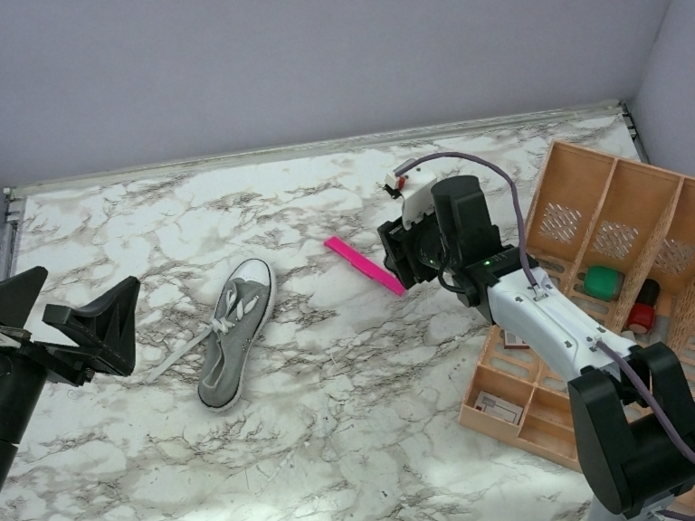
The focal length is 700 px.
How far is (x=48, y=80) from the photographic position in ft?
3.634

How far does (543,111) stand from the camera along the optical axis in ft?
4.273

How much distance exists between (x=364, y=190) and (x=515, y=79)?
0.328 meters

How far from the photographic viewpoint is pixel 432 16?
1.080m

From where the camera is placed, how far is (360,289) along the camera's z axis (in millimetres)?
1133

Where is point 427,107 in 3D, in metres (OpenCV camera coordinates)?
(0.145, -0.278, 1.262)

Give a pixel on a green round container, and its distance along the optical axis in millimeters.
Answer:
[601,280], 1075 millimeters

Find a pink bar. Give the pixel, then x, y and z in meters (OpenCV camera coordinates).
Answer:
(350, 257), at (0.005, -0.005, 1.144)

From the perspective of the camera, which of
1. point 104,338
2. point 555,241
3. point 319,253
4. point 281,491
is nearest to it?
point 104,338

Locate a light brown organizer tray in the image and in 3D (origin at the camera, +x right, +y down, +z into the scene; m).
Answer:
(672,208), at (0.393, -0.063, 0.841)

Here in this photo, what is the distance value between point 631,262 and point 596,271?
2.06 inches

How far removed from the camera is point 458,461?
98.4 cm

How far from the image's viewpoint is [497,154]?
1246 millimetres

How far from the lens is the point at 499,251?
81.3 cm

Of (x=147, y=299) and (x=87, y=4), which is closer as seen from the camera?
(x=87, y=4)

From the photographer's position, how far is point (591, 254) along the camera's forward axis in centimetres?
108.3

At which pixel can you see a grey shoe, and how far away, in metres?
(227, 355), 1.027 metres

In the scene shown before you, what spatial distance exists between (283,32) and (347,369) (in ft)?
1.737

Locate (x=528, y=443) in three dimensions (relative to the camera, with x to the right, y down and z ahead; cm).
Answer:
(24.6, 25.0, 94.9)

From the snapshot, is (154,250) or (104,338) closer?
(104,338)

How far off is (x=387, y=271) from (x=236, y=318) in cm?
26.0
